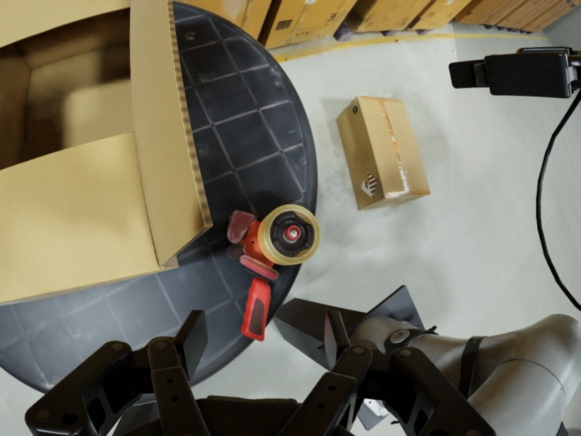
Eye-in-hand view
On the wrist cam picture, point 147,402 is away from where the fingers aim, vertically, by 304 millimeters down.
Depth-wise, along the approach, the red tape dispenser located at 260,297 lies in front of the fingers by 283 millimeters.
To line the gripper up with point 184,200, it should move 44 millimeters to the left and 68 millimeters up.
The range from the camera to point 147,402 is 411 millimeters.
The side-to-side move that centers the gripper on point 147,402 is 239 millimeters to the left.
